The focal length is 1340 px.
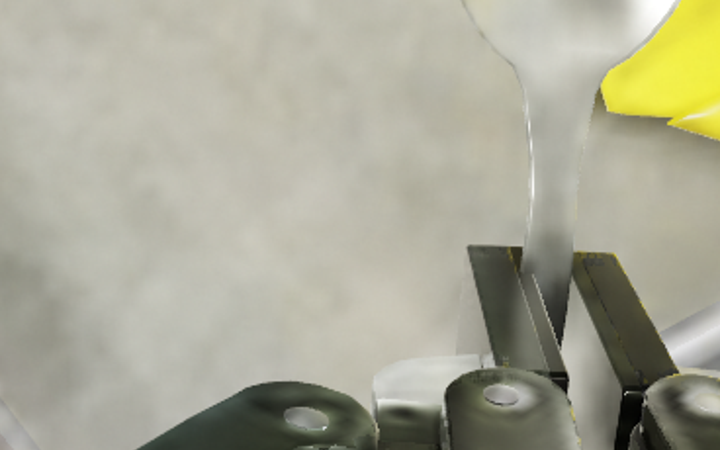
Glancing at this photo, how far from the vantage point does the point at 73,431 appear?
45.3 cm

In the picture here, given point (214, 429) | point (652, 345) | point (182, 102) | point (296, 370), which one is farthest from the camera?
point (296, 370)

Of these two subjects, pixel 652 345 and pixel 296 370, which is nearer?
pixel 652 345

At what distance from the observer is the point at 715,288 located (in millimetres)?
442

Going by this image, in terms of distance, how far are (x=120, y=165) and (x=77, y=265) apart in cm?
3.7

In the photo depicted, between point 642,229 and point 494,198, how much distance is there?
0.05m

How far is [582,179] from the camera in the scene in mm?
428

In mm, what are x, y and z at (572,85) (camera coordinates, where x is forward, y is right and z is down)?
(154, 24, -16)

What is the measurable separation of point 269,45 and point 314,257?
7.1 centimetres

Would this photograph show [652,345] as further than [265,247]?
No

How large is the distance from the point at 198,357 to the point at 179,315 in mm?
16

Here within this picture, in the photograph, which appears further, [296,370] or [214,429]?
[296,370]

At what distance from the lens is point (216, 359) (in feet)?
1.46

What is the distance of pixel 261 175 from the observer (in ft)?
1.39

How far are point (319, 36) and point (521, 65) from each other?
0.26 m

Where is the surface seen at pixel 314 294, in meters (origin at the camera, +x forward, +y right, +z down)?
(0.438, -0.015, 0.023)

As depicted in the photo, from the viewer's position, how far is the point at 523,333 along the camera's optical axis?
0.14 m

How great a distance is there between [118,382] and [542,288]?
1.012 ft

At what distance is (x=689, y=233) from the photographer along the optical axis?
0.43 meters

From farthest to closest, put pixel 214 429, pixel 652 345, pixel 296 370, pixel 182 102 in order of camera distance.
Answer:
1. pixel 296 370
2. pixel 182 102
3. pixel 652 345
4. pixel 214 429

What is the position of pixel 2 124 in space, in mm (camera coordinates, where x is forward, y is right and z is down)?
(416, -112, -31)

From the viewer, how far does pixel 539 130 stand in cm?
15.5

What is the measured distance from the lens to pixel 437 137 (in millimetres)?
421
